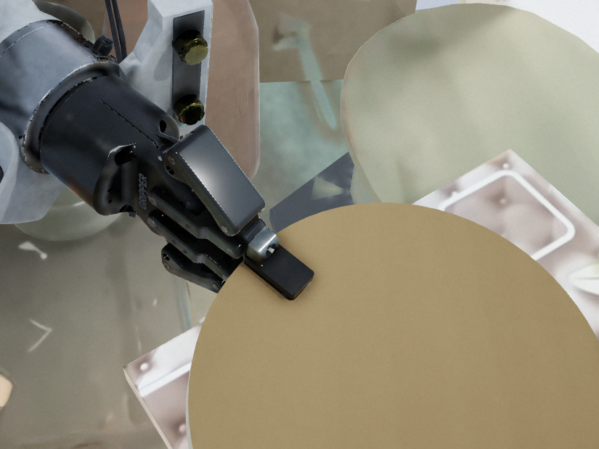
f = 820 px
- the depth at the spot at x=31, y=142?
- The spot at x=31, y=142 sits about 49.7 centimetres away.
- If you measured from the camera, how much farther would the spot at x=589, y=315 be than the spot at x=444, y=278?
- Depth difference is 12.3 centimetres.
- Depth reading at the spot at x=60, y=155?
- It's roughly 48.8 centimetres from the lens.
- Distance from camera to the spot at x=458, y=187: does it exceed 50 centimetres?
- Yes.
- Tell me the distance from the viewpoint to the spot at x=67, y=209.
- About 182.5 centimetres from the camera.
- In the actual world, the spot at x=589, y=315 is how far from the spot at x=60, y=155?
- ~40.0 centimetres
